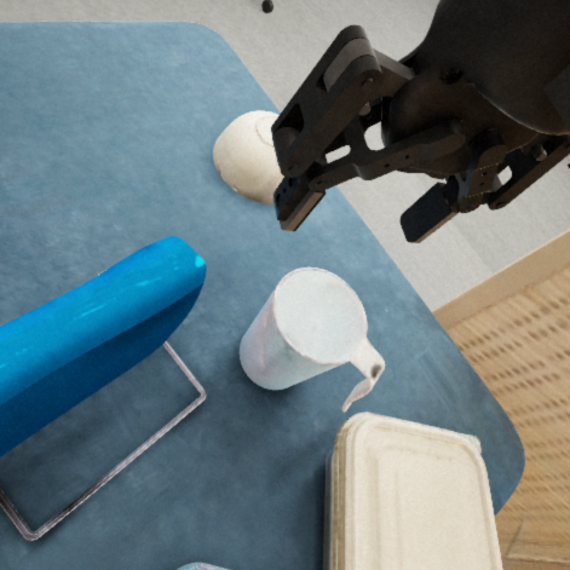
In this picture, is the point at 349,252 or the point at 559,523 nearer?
the point at 349,252

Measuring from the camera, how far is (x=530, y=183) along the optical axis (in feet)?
0.78

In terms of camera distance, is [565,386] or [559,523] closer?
[565,386]

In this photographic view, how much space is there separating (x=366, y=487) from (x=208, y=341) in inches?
6.96

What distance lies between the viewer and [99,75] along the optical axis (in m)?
0.48

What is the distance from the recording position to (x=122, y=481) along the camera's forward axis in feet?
1.03

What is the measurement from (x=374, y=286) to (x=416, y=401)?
13.5 cm

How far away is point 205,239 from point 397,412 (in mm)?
263

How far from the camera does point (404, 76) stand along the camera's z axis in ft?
0.54

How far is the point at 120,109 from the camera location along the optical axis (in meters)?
0.47

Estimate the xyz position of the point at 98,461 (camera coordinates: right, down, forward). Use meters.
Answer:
(-0.136, 0.129, 0.314)

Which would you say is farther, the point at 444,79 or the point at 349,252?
the point at 349,252

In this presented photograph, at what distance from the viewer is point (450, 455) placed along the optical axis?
0.35 metres

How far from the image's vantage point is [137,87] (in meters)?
0.50

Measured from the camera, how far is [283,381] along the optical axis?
1.187ft

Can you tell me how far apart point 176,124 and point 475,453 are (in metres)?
0.45

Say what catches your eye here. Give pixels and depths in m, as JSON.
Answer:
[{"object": "cup", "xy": [307, 318], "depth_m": 0.398}, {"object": "metal wire rack", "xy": [18, 518], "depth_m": 0.266}, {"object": "blue cloth", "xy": [9, 387], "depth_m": 0.183}]

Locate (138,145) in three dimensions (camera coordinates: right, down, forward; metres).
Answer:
(-0.158, -0.150, 0.459)
